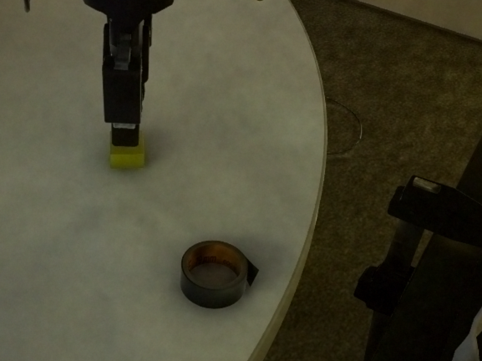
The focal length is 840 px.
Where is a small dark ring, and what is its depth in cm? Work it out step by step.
Pixel: (228, 251)
Edges: (188, 249), (238, 299)
Size in pixels = √((238 − 188)² + (299 − 249)²) = 71 px
True size ≈ 5.2 cm
Distance = focal length × true size / size in pixels = 840 × 5.2 / 71 = 61.5 cm
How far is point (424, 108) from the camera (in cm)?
205.0
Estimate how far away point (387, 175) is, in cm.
184.0
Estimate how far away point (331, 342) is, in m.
1.476
